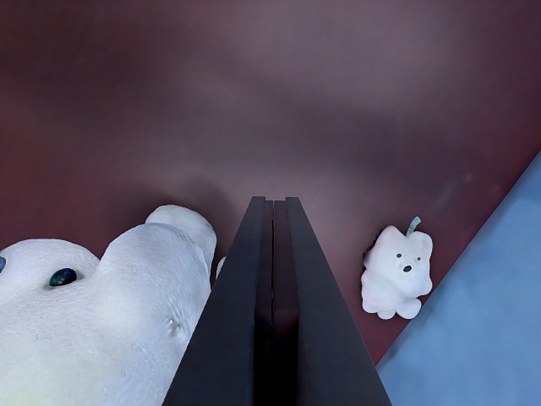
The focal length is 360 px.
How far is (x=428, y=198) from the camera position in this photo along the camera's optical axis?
296mm

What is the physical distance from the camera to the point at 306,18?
278 mm

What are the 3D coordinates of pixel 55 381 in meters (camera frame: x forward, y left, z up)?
(0.118, 0.070, -0.058)

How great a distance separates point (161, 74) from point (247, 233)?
260 millimetres

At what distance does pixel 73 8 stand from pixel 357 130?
0.796 feet

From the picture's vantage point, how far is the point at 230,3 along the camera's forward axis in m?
0.278

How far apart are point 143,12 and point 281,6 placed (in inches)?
4.25

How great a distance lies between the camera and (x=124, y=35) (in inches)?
11.19

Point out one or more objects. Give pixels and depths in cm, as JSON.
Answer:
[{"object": "small white plush toy", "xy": [407, 257], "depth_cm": 27.9}]

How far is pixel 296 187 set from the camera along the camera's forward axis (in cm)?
29.8

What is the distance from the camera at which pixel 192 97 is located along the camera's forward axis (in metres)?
0.290

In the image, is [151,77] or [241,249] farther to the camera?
[151,77]

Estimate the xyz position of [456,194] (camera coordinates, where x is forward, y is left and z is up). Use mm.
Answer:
(295, -153, 7)

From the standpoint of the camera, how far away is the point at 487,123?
286 millimetres

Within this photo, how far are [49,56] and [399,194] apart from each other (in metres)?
0.303

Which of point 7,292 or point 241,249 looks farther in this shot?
point 7,292

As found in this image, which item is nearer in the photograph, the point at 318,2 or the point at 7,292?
the point at 7,292

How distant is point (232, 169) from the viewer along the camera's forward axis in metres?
0.298
